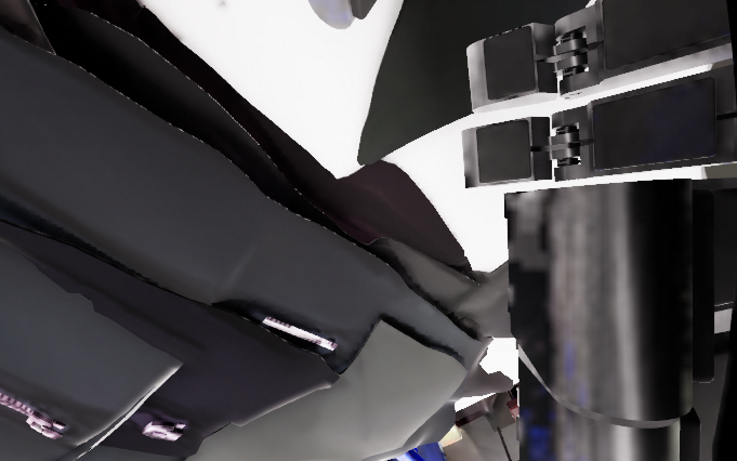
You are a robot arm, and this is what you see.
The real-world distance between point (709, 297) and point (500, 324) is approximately 26.9 cm.
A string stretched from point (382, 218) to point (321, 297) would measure 6.1 cm.
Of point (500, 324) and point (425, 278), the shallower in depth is point (425, 278).
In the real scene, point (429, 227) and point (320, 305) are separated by 8.4 cm, point to point.
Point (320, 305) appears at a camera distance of 20.6 cm.
